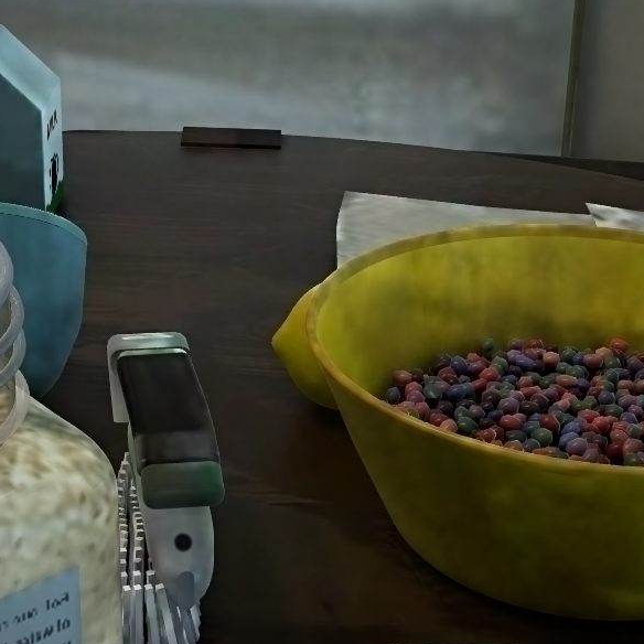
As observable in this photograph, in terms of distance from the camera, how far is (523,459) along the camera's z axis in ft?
1.385

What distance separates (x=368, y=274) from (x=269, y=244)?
0.637ft

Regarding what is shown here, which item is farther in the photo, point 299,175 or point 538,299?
point 299,175

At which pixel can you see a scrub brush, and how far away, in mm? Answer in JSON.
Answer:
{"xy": [170, 421], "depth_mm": 441}

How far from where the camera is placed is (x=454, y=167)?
83.7 centimetres

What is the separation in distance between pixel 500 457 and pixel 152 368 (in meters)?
0.103

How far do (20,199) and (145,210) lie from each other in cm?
6.2

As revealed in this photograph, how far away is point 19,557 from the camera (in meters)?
0.285

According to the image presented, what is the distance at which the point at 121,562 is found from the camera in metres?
0.438

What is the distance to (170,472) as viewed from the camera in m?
0.421

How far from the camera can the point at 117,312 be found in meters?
0.659

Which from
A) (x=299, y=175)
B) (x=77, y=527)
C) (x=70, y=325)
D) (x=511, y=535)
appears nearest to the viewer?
(x=77, y=527)

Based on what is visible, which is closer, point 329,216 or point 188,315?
point 188,315

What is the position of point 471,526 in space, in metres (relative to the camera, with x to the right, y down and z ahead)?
(0.040, 0.055, 0.453)

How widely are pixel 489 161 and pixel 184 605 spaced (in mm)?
461

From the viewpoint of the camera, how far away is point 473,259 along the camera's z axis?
569 mm

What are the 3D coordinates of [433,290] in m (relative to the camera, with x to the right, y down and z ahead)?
(0.037, -0.010, 0.561)

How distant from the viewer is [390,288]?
549 millimetres
